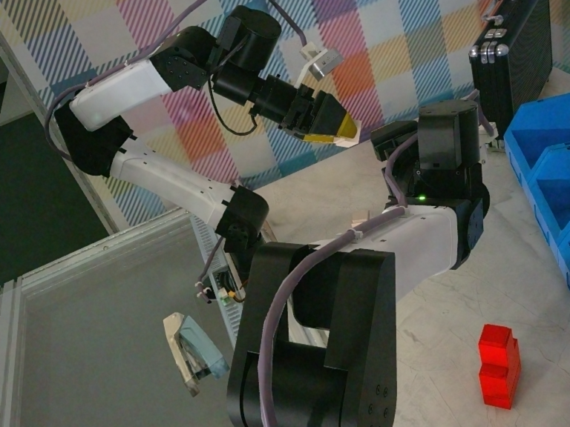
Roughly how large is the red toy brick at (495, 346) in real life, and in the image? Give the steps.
True span ≈ 4.7 cm
Opposite edges: (492, 363), (500, 326)
Apparent span = √((500 − 492)² + (363 − 326)²) = 38 px
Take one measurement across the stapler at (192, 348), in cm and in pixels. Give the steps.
True span ≈ 6.0 cm
Opposite edges: (175, 360), (209, 338)
Apparent span = √((209 − 175)² + (360 − 338)²) = 40 px
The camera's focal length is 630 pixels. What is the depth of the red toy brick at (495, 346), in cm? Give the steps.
Depth = focal length × true span / apparent span = 630 × 4.7 / 38 = 77.9 cm
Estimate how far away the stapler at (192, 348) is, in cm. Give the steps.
Depth = focal length × true span / apparent span = 630 × 6.0 / 40 = 94.5 cm
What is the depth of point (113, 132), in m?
1.011
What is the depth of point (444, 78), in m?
1.410
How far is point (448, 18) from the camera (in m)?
1.337
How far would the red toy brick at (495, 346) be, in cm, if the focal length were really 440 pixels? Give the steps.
Depth = focal length × true span / apparent span = 440 × 4.7 / 38 = 54.4 cm
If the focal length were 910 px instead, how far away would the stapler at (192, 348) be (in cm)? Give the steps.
Depth = focal length × true span / apparent span = 910 × 6.0 / 40 = 136.5 cm
